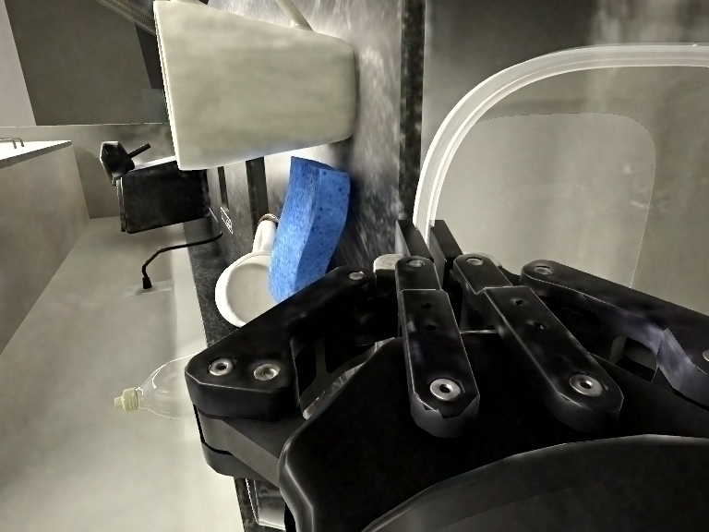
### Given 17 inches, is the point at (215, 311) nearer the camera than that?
No

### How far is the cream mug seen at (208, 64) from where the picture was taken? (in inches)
8.6 inches

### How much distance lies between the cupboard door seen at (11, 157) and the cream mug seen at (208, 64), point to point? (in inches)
43.8 inches

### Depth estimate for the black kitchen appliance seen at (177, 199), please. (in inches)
55.2 inches

